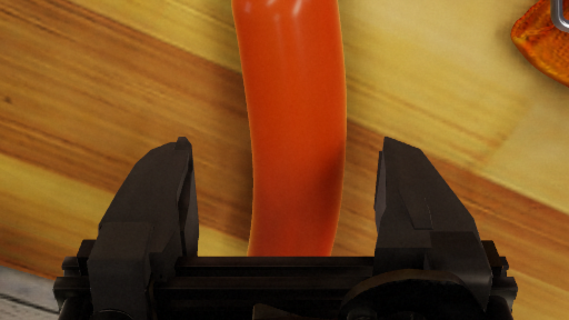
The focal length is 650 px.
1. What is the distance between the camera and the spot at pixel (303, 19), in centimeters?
~15.6 cm.
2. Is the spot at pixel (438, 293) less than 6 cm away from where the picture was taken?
No.
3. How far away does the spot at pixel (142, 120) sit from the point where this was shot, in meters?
~0.202 m.
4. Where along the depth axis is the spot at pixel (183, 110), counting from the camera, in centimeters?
~20.0 cm.
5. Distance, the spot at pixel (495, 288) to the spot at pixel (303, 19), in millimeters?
~75 mm.
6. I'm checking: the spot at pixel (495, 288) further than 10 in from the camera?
No.
